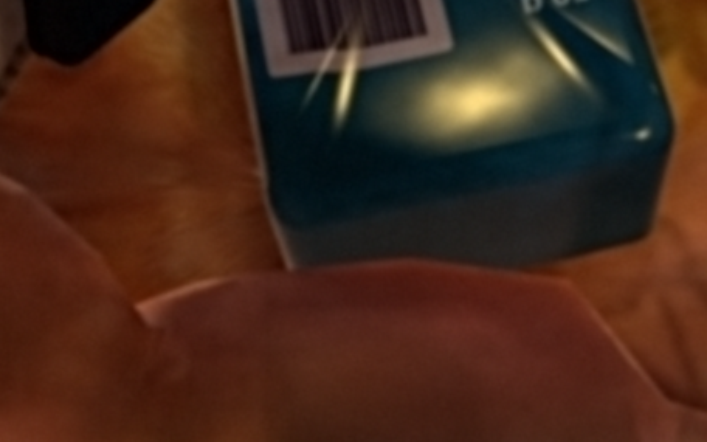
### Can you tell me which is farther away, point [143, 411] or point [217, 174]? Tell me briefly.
Point [217, 174] is further away.

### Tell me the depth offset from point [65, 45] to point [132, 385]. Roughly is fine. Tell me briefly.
Approximately -7 centimetres.

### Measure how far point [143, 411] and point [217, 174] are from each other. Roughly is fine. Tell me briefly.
About 12 centimetres apart.

